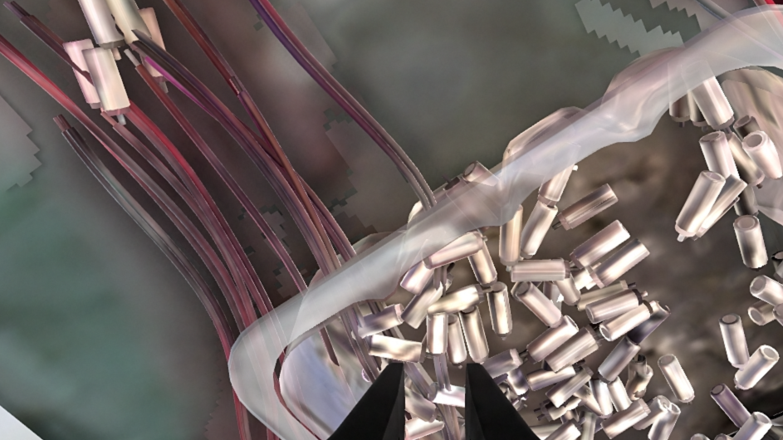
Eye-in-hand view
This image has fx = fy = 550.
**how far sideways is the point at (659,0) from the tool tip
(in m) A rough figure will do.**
Just about 0.05 m right.

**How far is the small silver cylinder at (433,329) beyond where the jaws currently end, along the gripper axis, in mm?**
18 mm along the approach axis.

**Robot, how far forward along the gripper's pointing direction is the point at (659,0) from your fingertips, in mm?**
Something like 36 mm.

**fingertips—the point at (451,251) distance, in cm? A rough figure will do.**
That's about 3 cm.

